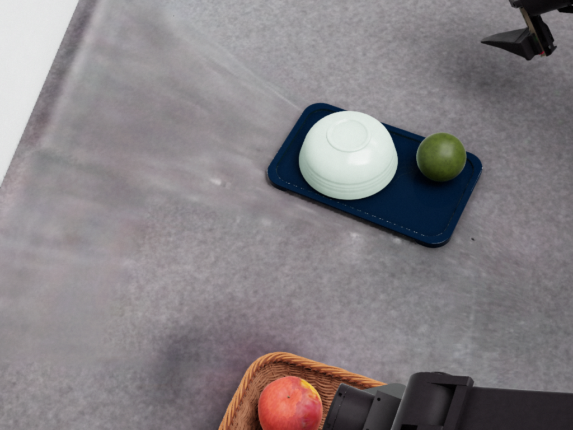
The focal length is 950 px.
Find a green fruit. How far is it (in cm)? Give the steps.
Pixel: (441, 161)
Endpoints: (423, 139), (458, 174)
Span in the image = sqrt((458 - 423)**2 + (174 - 139)**2) = 49 px
Actual span ~ 6.6 cm
Depth = focal length * actual span / span in the image = 950 * 6.6 / 49 = 128.0 cm
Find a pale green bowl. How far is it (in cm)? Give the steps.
Pixel: (341, 164)
Endpoints: (305, 138), (394, 174)
Span in the image = sqrt((394 - 305)**2 + (174 - 138)**2) = 96 px
Actual span ~ 13.1 cm
Depth = focal length * actual span / span in the image = 950 * 13.1 / 96 = 129.6 cm
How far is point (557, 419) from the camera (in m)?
0.69
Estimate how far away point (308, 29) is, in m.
1.48
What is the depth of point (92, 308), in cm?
121.5
